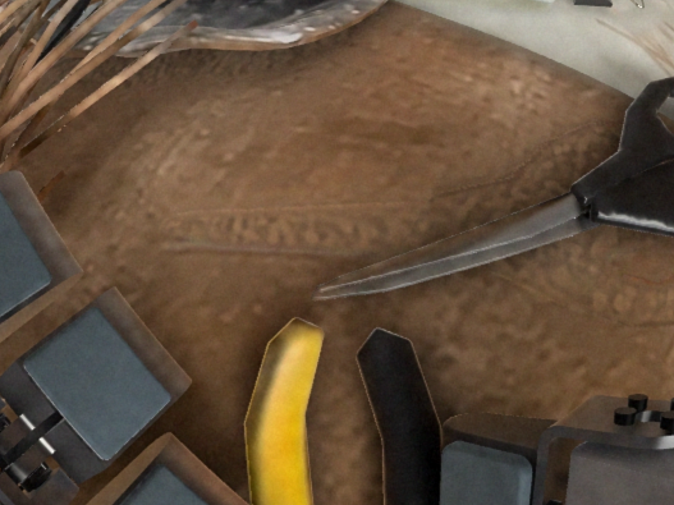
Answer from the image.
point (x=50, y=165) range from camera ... 14.4 cm
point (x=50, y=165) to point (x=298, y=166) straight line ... 9.2 cm
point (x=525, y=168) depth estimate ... 13.0 cm
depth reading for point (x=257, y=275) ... 12.2 cm
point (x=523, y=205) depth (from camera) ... 12.5 cm
